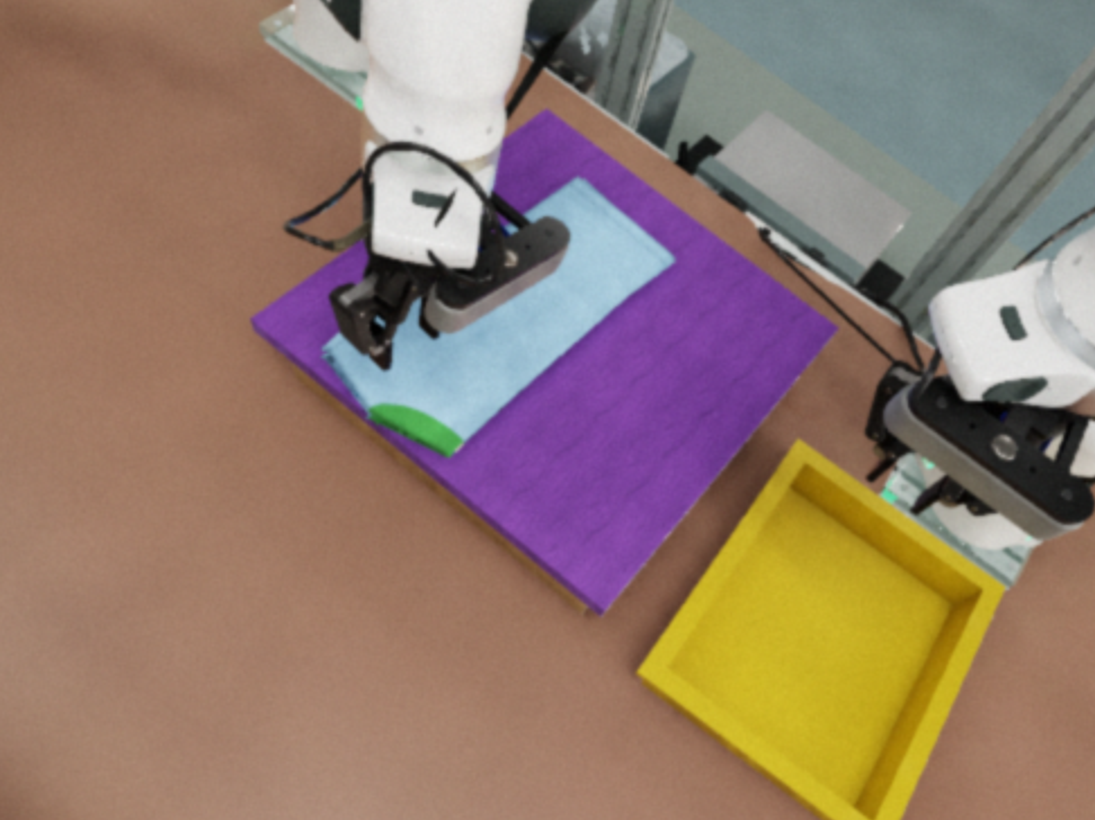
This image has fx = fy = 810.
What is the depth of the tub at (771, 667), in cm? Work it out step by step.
Physical span ≈ 29.0 cm
Edge pixels: (712, 562), (943, 722)
Span in the image = sqrt((943 - 712)^2 + (722 - 562)^2) = 281 px
Depth = focal length * physical span / span in the image = 810 * 29.0 / 281 = 83.6 cm
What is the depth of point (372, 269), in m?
0.592
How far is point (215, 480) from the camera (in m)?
0.840
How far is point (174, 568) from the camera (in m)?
0.795
